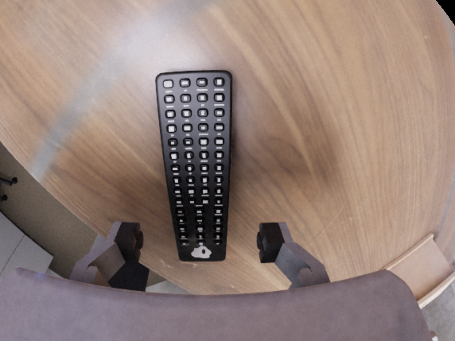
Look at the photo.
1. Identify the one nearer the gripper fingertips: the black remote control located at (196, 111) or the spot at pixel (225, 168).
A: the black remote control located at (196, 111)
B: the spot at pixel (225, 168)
B: the spot at pixel (225, 168)
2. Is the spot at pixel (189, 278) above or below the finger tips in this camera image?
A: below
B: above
A: below
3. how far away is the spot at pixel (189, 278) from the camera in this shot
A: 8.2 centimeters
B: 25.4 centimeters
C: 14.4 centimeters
B: 25.4 centimeters
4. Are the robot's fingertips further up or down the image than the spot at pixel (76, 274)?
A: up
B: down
A: up
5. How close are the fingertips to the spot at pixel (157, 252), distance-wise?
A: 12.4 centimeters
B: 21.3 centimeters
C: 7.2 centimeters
A: 12.4 centimeters
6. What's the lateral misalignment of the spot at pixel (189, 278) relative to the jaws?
1.8 centimeters left
